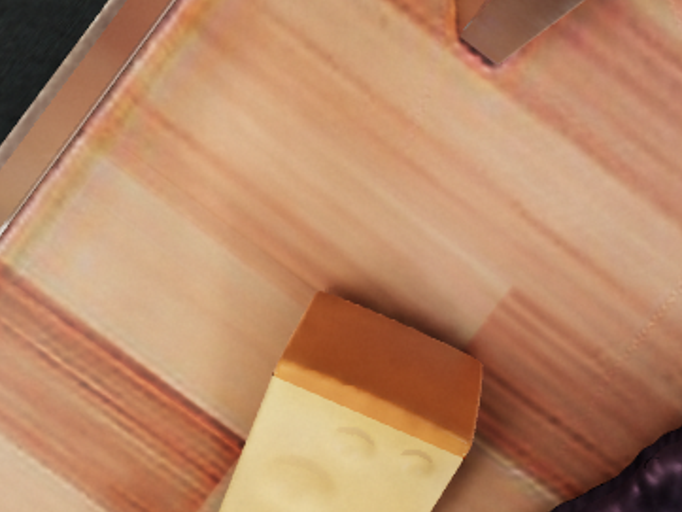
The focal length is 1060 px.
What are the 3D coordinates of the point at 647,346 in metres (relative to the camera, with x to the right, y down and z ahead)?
(0.065, 0.019, 0.220)

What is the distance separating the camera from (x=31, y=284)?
0.23 metres

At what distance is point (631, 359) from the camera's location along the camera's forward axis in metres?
0.22

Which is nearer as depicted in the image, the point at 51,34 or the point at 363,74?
the point at 363,74

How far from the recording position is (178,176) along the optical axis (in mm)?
225

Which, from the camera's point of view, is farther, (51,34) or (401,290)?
(51,34)

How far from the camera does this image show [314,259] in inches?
8.81

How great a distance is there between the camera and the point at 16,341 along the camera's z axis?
0.23 meters

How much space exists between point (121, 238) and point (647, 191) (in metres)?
0.11

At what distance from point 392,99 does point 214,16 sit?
40mm

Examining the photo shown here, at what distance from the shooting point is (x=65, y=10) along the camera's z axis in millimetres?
360

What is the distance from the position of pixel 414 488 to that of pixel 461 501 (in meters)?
0.03

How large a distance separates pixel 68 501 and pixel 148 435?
2.2 cm

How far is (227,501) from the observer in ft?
0.72

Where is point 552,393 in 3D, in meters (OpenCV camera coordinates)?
(0.045, 0.029, 0.222)

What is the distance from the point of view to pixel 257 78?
222 millimetres
